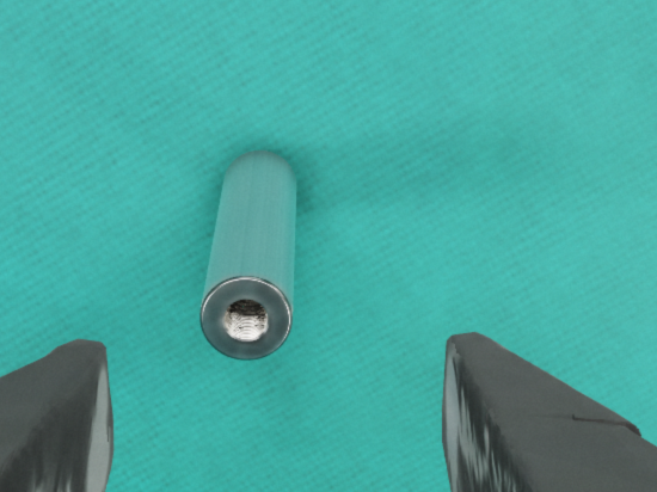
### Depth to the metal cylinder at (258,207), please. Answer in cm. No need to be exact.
Approximately 21 cm.

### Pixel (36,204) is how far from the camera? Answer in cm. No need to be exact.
Approximately 23 cm.

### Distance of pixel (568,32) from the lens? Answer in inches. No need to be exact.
Approximately 9 in.

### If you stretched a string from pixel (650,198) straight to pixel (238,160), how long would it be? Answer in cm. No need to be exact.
Approximately 7 cm.

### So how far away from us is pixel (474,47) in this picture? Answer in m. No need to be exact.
Approximately 0.22 m.

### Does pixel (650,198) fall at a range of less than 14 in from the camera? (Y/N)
Y.

